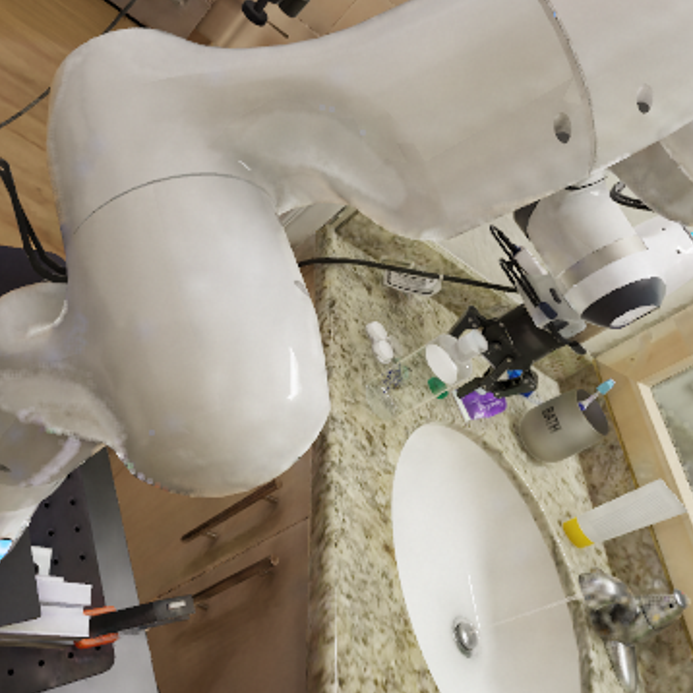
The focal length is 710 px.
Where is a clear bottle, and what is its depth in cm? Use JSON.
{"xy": [422, 366], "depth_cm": 81.5}
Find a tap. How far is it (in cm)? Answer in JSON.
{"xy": [632, 630], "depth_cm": 90.3}
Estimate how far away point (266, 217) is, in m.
0.331
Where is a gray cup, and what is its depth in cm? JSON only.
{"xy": [560, 421], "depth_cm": 101.8}
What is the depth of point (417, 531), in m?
1.015
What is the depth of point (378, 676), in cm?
65.1
